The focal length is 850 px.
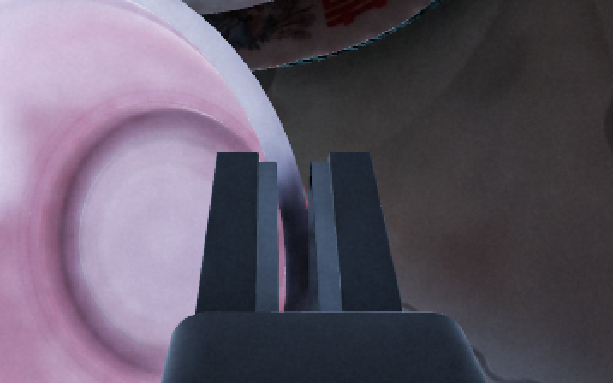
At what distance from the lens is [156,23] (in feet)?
0.522

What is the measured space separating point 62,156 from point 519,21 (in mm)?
139

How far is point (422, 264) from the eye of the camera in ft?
0.876

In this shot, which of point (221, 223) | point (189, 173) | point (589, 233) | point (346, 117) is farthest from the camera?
point (346, 117)

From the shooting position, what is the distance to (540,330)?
0.844 ft

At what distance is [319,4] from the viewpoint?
0.779 feet

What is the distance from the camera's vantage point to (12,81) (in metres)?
0.197

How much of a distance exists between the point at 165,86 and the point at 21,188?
0.049m

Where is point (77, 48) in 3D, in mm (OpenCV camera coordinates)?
(-53, -33, 192)

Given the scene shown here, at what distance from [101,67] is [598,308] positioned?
157 millimetres

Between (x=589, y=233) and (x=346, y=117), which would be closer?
(x=589, y=233)

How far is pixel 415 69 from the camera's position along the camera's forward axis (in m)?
0.265

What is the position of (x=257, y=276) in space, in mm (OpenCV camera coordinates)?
(-7, 12, 116)

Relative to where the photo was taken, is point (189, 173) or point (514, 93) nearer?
point (189, 173)

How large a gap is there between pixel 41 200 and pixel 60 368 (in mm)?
43

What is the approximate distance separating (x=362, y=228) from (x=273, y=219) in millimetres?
13

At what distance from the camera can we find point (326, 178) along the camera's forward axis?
131mm

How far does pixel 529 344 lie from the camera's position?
259 mm

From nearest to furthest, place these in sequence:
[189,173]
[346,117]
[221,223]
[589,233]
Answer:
[221,223]
[189,173]
[589,233]
[346,117]

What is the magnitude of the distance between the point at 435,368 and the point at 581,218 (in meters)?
0.205

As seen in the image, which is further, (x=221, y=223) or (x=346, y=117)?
(x=346, y=117)

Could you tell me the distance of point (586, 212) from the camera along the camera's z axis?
251mm

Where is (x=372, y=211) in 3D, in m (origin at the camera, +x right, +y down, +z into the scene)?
(0.010, 0.003, 0.125)
